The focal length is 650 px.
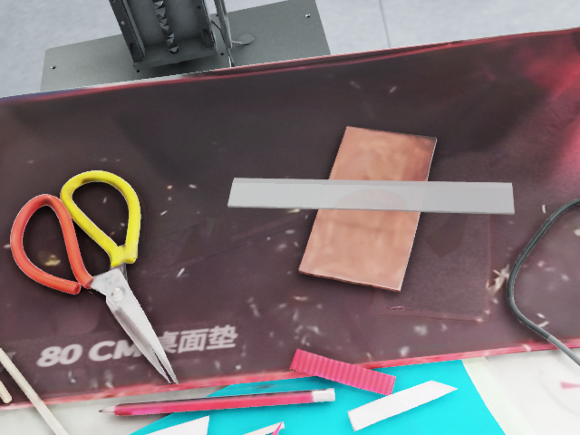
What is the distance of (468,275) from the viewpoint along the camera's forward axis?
0.443 meters

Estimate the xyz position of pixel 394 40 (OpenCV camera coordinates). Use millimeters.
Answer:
(279, -473, 1736)

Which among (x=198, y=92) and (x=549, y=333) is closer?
(x=549, y=333)

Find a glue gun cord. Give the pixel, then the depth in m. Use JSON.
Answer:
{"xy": [514, 272], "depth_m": 0.435}

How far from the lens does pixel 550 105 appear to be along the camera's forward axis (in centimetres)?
52.3

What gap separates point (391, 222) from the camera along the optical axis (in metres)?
0.470

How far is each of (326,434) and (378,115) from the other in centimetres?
26.4

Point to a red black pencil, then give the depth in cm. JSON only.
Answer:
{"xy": [324, 394], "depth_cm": 40.5}

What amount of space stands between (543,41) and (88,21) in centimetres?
169.0

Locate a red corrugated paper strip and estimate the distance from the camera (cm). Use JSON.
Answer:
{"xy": [366, 378], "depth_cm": 40.9}

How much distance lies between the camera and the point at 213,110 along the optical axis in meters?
0.566

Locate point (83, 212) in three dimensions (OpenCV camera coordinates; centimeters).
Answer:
(-16.5, -0.4, 52.0)

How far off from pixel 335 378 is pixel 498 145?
22.7cm

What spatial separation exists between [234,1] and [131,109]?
1463mm

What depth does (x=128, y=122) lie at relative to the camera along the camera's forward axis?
0.569 meters

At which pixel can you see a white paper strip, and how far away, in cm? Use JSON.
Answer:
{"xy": [422, 391], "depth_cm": 40.1}

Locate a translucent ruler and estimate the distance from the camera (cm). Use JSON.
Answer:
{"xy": [260, 197], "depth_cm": 49.7}

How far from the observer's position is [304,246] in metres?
0.476

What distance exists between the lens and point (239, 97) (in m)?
0.571

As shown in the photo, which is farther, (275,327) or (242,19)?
(242,19)

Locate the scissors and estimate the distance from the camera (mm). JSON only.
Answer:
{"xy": [125, 300], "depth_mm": 460}

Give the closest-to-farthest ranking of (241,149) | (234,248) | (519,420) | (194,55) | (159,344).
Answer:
(519,420)
(159,344)
(234,248)
(241,149)
(194,55)

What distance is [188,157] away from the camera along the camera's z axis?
539mm
